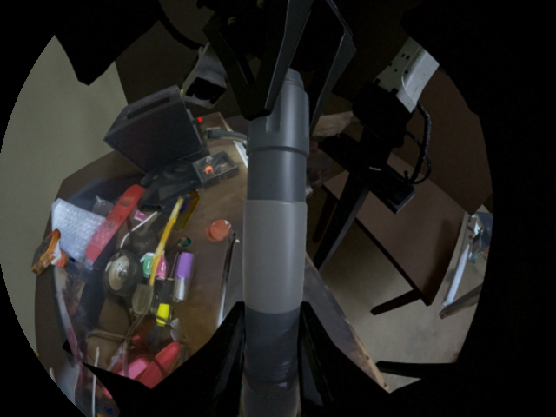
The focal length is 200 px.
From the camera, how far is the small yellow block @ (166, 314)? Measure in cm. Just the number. 18.3
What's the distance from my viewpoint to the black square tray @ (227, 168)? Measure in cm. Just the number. 34.5
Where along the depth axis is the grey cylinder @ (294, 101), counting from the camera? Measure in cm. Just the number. 7.5
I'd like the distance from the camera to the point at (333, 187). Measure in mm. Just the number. 731
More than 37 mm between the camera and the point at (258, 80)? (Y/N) Y
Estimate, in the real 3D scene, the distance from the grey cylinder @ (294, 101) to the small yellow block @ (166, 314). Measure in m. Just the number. 0.248
